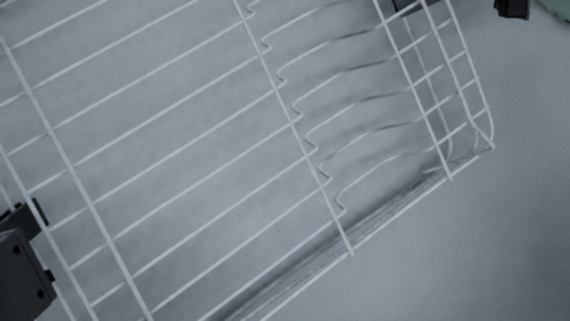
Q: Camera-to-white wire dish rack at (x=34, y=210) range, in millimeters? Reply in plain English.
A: Estimated at 605 millimeters.
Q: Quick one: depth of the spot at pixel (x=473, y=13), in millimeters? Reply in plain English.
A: 973 millimeters, roughly.
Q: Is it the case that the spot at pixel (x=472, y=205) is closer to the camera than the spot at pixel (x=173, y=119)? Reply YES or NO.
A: NO
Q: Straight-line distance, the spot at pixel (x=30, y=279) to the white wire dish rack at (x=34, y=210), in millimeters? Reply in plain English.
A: The distance is about 93 millimeters.
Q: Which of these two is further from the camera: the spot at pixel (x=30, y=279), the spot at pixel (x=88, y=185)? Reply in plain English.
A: The spot at pixel (x=88, y=185), I'd say.
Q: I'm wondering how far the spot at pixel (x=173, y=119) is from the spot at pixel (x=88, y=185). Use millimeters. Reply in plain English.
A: Looks like 90 millimeters.
